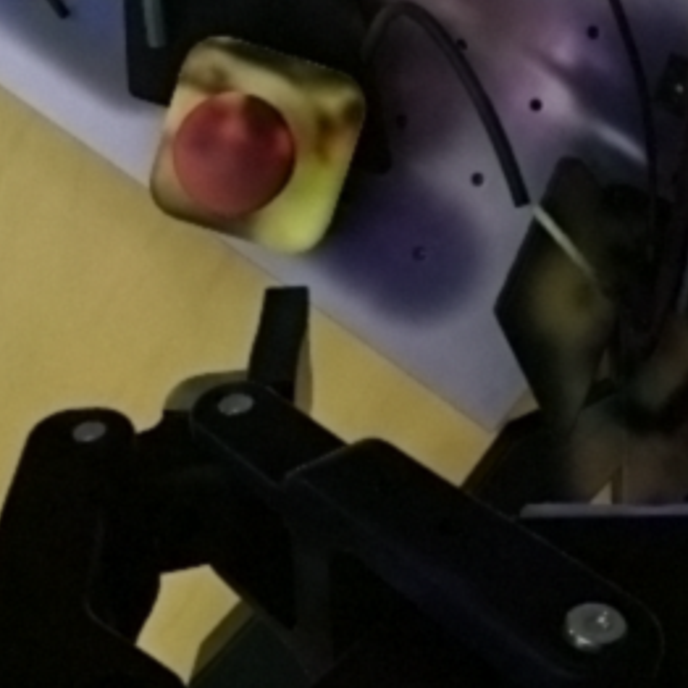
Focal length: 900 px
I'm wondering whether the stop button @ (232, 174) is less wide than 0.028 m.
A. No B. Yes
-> A
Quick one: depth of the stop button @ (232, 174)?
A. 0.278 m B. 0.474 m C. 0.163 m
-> A
